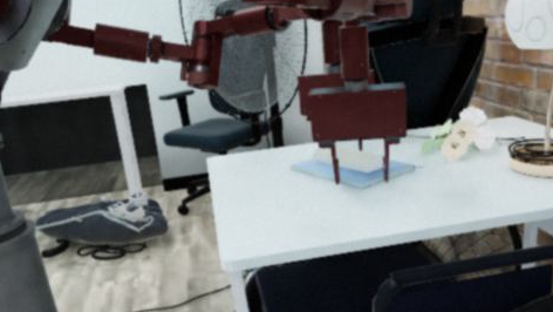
The camera sees the point at (375, 202) at a depth of 0.907 meters.
The distance between the camera and the office chair at (214, 137) comes out to 2.890 meters.
The camera depth at the point at (12, 280) is 0.947 meters.
Comparing how far the point at (539, 131) and the dark bag at (99, 229) are from the camera, the nearer is the point at (539, 131).
Relative to the camera, the point at (315, 115) sits at a depth of 0.931 meters.
The point at (472, 189) appears at a camera distance of 0.918 meters.
Going straight from the office chair at (214, 137) to the point at (280, 171) covers 1.787 meters.
The camera is separated from the point at (280, 171) by 1.138 meters.
